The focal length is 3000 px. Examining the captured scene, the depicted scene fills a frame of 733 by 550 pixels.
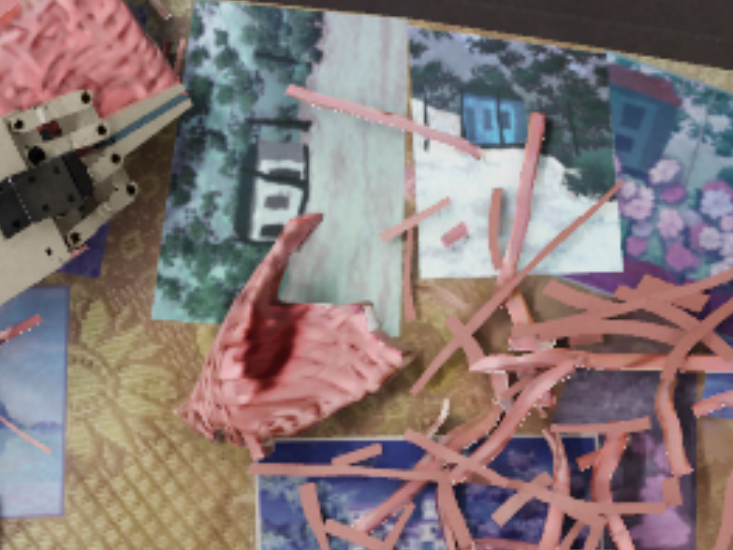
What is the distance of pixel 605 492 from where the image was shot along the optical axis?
1537 millimetres

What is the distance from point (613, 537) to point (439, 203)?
0.205 metres

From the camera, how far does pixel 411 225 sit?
63.04 inches

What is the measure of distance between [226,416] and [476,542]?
14.4 cm

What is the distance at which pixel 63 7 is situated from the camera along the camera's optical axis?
61.83 inches

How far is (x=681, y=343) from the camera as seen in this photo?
5.131 ft

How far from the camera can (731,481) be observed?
152.2 cm

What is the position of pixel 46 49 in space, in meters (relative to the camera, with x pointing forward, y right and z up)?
(1.571, -0.168, 0.119)

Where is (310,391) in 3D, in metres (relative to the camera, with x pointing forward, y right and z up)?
(1.560, -0.029, -0.061)

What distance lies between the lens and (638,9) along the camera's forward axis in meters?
2.440

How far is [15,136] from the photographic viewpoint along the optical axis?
1.519 metres

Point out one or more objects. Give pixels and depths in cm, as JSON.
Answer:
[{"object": "pink strip", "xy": [509, 259], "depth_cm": 159.5}]

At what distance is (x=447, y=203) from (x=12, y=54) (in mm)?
244

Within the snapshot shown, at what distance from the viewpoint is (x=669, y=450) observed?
154.9 centimetres

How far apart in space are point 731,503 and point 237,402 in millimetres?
255
